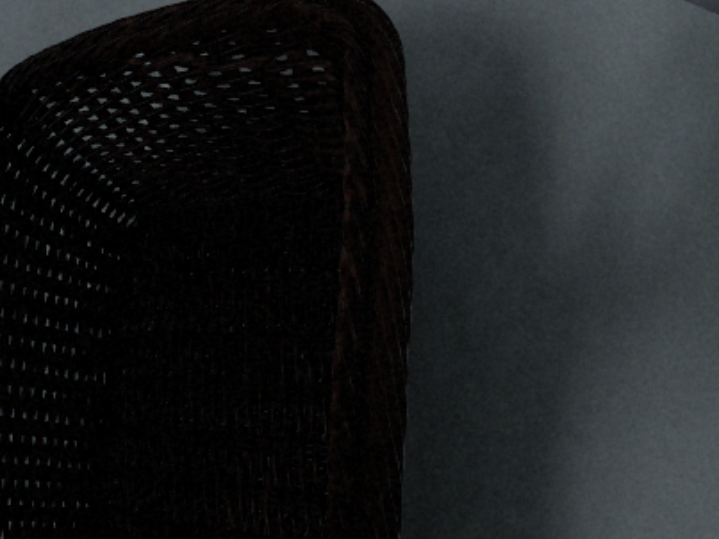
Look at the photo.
- I'm trying to figure out how much farther back the spot at pixel (625, 207) is than the spot at pixel (371, 43). Any idea?
A. 1.5 inches
B. 2.7 inches
C. 4.7 inches
- B
- I'm trying to figure out how much farther back the spot at pixel (441, 227) is than the spot at pixel (507, 436). Any idea?
A. 1.2 inches
B. 0.7 inches
- A
- From this vantage point, how far off is the spot at pixel (602, 293)?
A. 7.8 inches
B. 4.3 inches
C. 14.0 inches
- A
- From the dark brown woven basket near (338, 159), how far is the spot at pixel (245, 140)?
A. 6.8 inches
B. 2.4 inches
C. 1.5 inches
D. 4.1 inches
- C
- Give the 3D distance separating the spot at pixel (184, 157) and the spot at pixel (625, 207).
A. 7.1 inches
B. 10.7 inches
C. 16.2 inches
- A
- I need to know: is the dark brown woven basket near (338, 159) over 4 inches from the camera?
A. No
B. Yes
- B
- In this picture, how far from the camera is the spot at pixel (245, 140)?
A. 4.2 inches
B. 8.1 inches
C. 30.4 inches
D. 15.7 inches
- B
- Find the depth of the spot at pixel (184, 157).
A. 4.9 inches
B. 8.6 inches
- B
